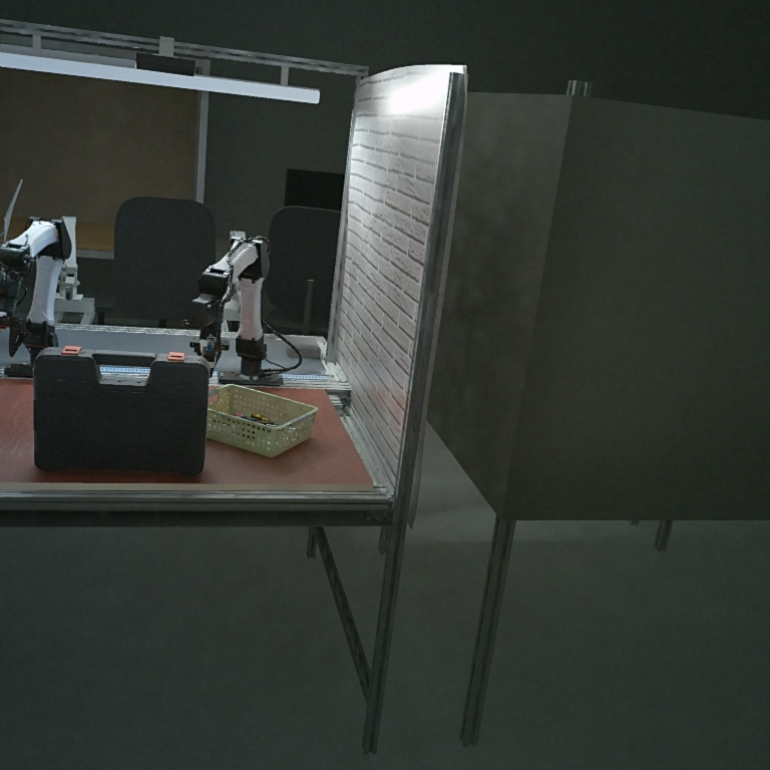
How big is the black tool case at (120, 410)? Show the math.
Physical size ≈ 37.3 cm
Opposite edges: (33, 408), (207, 413)
Size in pixels = √((207 − 33)² + (413 − 408)²) = 174 px
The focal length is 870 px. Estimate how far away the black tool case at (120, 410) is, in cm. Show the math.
Distance = focal length × physical size ÷ size in pixels = 870 × 37.3 ÷ 174 = 186.5 cm
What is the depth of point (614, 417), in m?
2.122
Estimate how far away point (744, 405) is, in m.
2.195
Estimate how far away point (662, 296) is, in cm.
204.4
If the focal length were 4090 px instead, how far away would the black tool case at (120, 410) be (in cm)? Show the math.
Distance = focal length × physical size ÷ size in pixels = 4090 × 37.3 ÷ 174 = 876.8 cm
